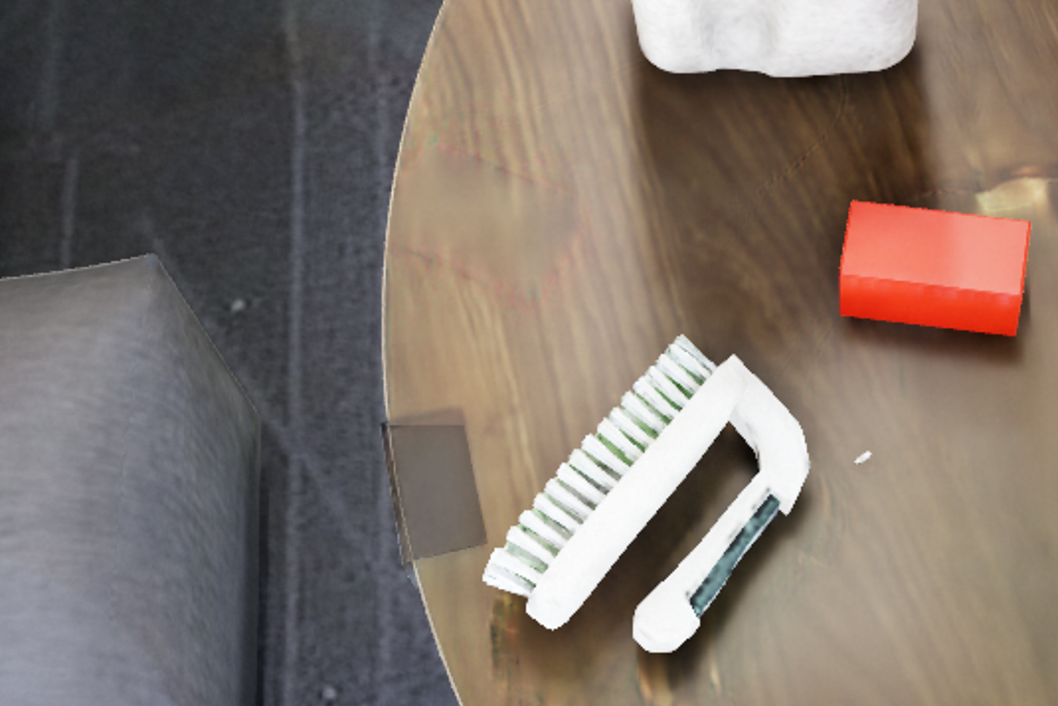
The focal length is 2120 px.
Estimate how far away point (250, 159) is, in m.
2.021
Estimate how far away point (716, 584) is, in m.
0.655
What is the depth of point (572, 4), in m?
0.767
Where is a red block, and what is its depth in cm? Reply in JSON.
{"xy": [920, 250], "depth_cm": 68.8}
